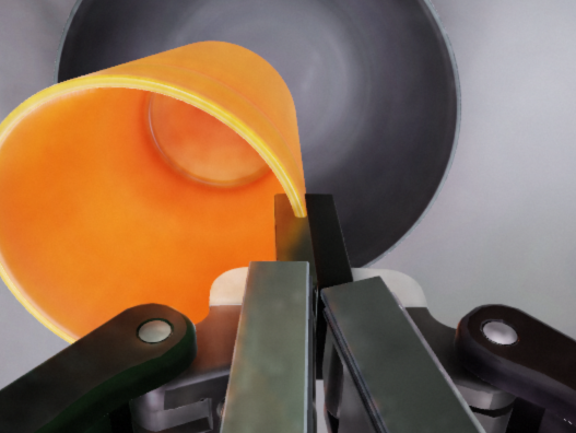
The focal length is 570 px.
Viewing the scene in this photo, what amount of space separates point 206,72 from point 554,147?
236 millimetres

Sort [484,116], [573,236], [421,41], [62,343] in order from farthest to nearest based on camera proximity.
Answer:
[62,343], [573,236], [484,116], [421,41]

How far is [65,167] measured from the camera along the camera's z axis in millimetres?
159

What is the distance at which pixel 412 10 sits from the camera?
0.234m

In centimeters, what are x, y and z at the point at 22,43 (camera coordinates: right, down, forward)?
(-14.0, -9.1, 29.2)

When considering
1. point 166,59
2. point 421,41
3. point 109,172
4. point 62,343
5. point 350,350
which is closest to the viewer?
point 350,350

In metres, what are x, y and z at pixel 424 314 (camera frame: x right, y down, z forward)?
(0.023, 0.017, 0.100)

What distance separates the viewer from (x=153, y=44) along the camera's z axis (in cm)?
27.9

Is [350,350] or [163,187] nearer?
[350,350]

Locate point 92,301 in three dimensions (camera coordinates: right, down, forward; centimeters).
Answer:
(-5.4, 2.3, 15.8)

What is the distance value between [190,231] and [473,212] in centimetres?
19.2

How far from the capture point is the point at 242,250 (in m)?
0.178

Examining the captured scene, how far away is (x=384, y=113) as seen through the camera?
288mm

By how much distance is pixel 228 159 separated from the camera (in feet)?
0.675

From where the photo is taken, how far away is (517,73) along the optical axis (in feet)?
0.945

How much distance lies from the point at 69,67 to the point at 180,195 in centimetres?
8.7

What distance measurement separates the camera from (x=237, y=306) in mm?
100

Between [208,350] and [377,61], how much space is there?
21.8 centimetres

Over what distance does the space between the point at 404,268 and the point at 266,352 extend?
0.284 m

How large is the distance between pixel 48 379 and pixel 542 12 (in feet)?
0.904

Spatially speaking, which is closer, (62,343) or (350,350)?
(350,350)

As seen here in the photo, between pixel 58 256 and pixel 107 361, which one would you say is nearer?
pixel 107 361

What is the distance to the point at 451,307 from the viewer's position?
0.359 metres
